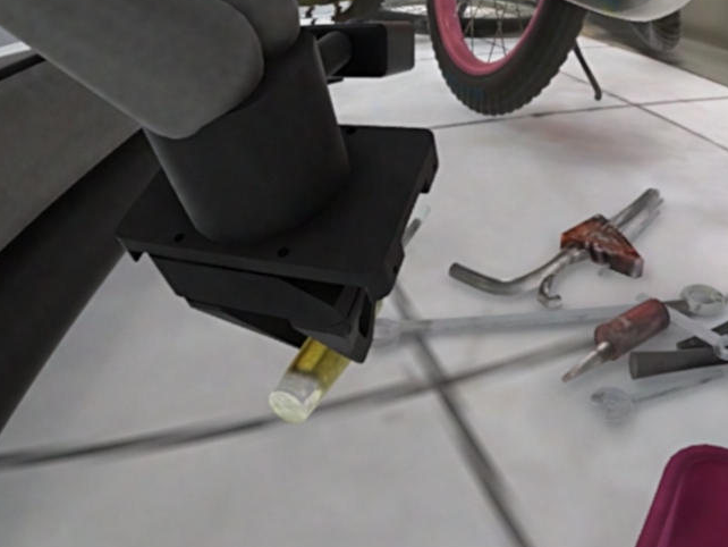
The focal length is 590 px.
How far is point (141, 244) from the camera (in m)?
0.18
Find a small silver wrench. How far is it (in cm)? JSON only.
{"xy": [623, 395], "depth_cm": 29.6}
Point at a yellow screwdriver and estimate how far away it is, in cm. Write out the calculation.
Location: (316, 365)
Opposite edges: (286, 368), (325, 395)
Apparent span = sqrt((325 - 286)^2 + (395 - 368)^2) = 47 px
Real span: about 1.9 cm
Distance = focal length * real span / apparent span = 590 * 1.9 / 47 = 23.9 cm
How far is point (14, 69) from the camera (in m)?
0.30
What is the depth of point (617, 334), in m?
0.32
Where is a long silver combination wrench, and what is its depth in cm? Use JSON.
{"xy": [418, 324], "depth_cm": 36.6}
